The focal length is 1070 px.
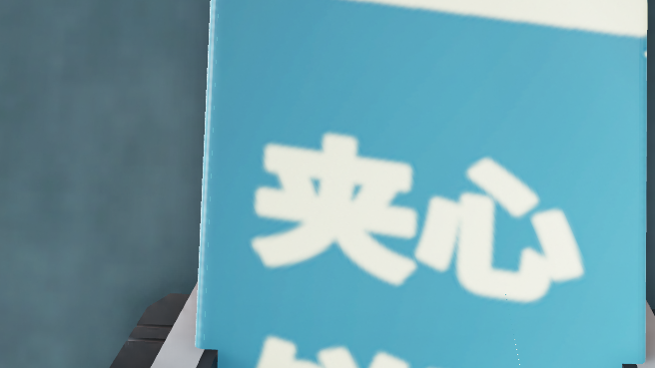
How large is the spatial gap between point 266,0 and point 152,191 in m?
0.052

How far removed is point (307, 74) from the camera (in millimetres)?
127

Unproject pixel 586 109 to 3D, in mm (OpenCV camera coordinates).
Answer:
(30, -9, 124)

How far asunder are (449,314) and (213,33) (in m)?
0.043

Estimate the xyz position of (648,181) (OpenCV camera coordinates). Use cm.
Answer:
(5.0, 0.0, 16.4)

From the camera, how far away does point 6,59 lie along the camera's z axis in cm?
17.4

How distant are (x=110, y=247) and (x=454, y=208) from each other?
67 millimetres

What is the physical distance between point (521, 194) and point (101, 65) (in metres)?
0.079

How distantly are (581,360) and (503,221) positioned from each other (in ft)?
0.059

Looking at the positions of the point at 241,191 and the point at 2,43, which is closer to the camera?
the point at 241,191

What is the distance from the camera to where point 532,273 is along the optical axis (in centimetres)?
12.3

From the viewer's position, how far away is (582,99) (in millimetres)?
124

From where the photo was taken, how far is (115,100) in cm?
17.2

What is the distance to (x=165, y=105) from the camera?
0.561ft

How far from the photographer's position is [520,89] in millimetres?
124

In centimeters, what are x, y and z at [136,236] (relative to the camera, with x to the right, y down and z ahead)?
(-3.0, 0.8, 16.9)

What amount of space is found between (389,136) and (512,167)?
0.048 ft

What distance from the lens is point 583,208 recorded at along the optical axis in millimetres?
123

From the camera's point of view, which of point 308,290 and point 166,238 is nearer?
point 308,290

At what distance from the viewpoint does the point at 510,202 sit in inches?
4.87

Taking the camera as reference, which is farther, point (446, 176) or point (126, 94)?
point (126, 94)
